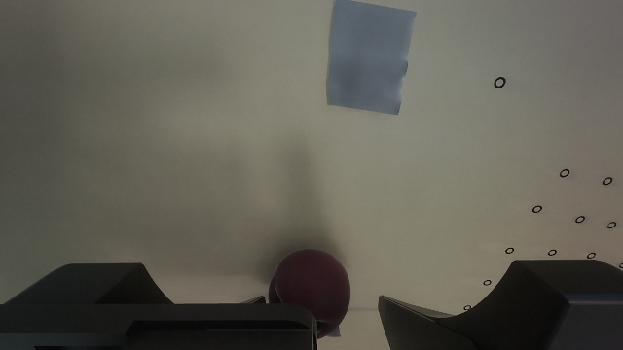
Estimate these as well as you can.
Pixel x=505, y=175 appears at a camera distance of 5.8 inches.
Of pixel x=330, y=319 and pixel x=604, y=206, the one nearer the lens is pixel x=330, y=319.
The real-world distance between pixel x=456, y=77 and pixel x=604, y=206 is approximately 6.1 inches.
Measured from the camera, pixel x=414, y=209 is 6.1 inches away.
